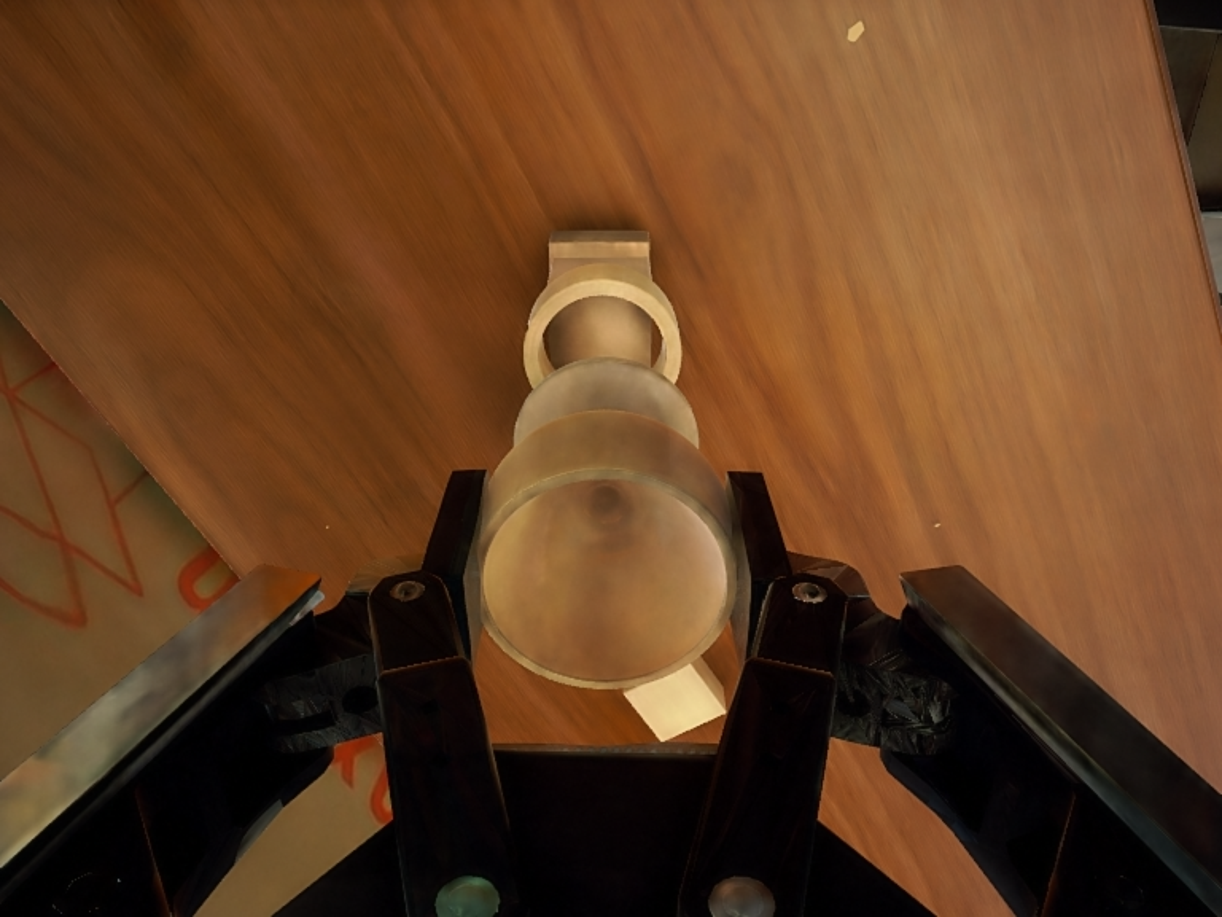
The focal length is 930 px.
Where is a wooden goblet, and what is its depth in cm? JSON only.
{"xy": [564, 540], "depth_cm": 18.5}
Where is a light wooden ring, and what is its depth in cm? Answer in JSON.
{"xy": [594, 276], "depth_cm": 23.0}
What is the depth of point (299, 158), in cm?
27.2
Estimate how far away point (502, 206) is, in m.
0.278
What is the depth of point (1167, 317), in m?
0.295
